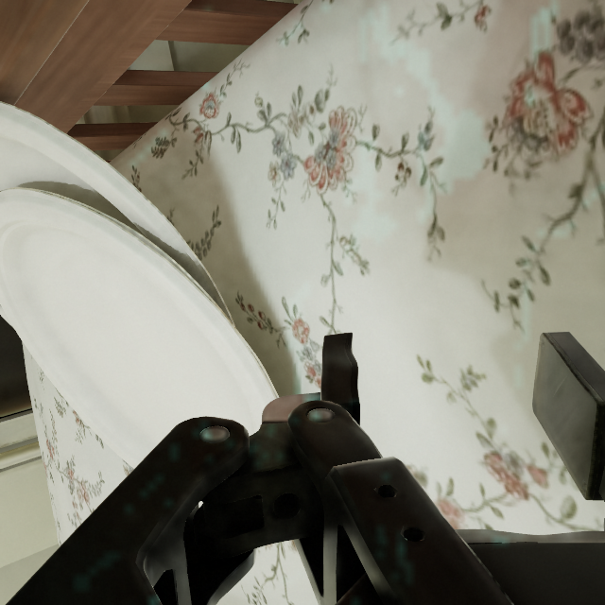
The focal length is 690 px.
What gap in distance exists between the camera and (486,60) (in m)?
0.27

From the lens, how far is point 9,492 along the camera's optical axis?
2.843 ft

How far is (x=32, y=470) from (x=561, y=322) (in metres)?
0.80

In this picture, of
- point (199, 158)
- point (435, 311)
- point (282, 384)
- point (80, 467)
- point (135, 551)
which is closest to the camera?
point (135, 551)

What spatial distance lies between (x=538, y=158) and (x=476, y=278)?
55mm

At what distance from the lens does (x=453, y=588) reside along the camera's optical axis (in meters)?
0.08

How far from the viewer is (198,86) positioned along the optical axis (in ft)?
1.62

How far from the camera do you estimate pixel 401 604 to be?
0.08m

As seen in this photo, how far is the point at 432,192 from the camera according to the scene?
0.29 metres

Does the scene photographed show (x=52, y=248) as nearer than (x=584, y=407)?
No

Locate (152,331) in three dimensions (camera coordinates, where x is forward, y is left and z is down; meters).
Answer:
(0.405, 0.088, 0.017)

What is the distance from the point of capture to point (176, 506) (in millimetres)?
99

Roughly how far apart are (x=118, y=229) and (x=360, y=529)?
27.5 centimetres

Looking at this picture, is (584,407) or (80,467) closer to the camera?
(584,407)

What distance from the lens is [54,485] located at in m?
0.73

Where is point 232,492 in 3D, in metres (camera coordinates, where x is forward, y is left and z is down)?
(0.115, 0.012, 0.032)
